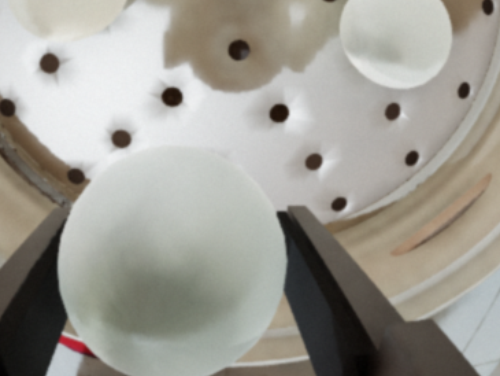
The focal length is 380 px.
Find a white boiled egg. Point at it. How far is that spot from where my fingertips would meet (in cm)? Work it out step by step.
Where the fingertips would meet: at (180, 236), depth ≈ 8.3 cm
White boiled egg: at (195, 271), depth ≈ 4.7 cm
Forward = object depth - fingertip depth = 4.7 - 8.3 = -3.6 cm
Right of the fingertips ≈ 0.3 cm
Down from the fingertips ≈ 0.4 cm
Straight-line distance = √(forward² + right² + down²) = √((-3.6)² + 0.3² + 0.4²) = 3.6 cm
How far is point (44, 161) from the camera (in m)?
0.167
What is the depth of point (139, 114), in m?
0.157
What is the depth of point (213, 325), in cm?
4.8
